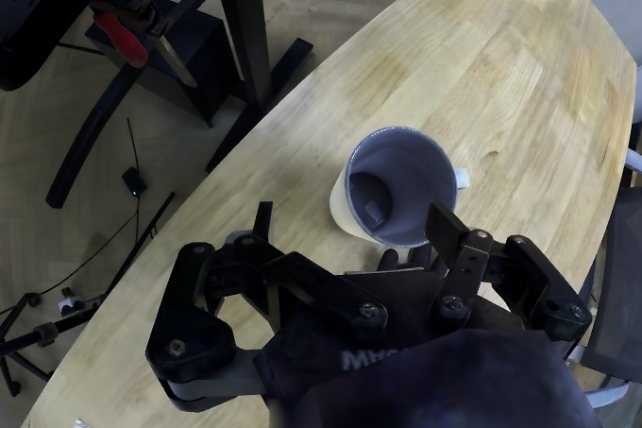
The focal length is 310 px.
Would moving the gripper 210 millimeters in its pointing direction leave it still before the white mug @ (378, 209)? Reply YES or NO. NO
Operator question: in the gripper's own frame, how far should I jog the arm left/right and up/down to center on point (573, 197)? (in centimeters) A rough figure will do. 40 centimeters to the right, then 5 centimeters down
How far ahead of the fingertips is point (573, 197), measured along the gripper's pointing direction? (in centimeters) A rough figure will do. about 15 centimeters
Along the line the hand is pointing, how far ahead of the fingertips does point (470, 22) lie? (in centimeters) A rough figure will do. about 28 centimeters
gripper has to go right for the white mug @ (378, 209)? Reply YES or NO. YES
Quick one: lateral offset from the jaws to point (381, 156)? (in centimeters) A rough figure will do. 4 centimeters to the right
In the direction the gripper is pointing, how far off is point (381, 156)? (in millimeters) about 94 millimeters
